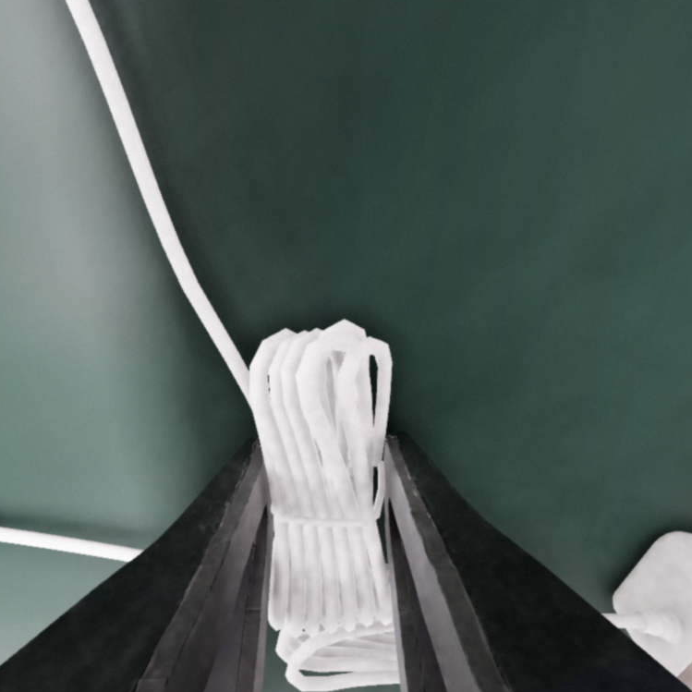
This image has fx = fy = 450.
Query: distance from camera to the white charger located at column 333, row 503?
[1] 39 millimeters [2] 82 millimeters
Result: [2]
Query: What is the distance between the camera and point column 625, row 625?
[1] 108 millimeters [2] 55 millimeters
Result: [1]
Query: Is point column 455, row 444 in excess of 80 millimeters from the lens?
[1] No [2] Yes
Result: [2]
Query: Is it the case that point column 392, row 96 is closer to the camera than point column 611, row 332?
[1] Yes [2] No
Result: [1]
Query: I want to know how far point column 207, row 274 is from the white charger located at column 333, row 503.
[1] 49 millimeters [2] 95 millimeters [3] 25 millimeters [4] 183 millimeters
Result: [1]
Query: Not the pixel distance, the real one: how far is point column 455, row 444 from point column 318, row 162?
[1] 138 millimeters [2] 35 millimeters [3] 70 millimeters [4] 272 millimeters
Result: [3]
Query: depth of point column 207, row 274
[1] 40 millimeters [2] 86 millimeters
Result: [2]
